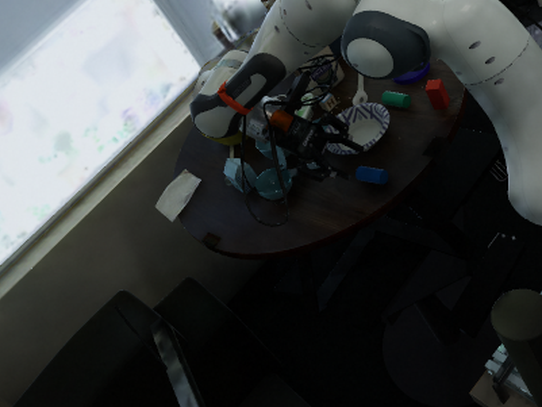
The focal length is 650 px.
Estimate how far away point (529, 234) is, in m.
2.318
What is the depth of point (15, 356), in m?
2.191
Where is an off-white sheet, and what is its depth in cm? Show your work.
Pixel: (187, 184)
Edges: (163, 213), (192, 174)
Apparent size = √((192 − 163)² + (213 − 174)²) = 49 px
Real size ≈ 12.2 cm
Depth = focal length × real size / apparent size = 650 × 12.2 / 49 = 161.8 cm
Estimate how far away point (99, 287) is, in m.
2.296
